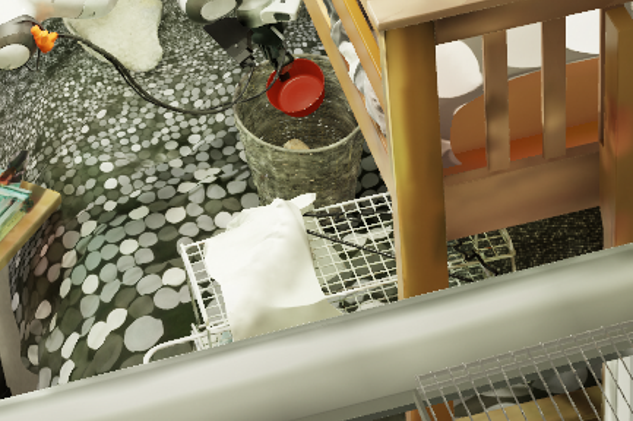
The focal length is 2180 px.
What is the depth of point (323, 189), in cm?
432.6
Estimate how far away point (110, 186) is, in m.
4.586
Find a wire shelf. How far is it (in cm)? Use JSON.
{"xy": [186, 262], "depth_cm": 386.8}
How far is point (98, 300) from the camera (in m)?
4.367
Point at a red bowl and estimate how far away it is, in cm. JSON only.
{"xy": [307, 82], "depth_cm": 429.9}
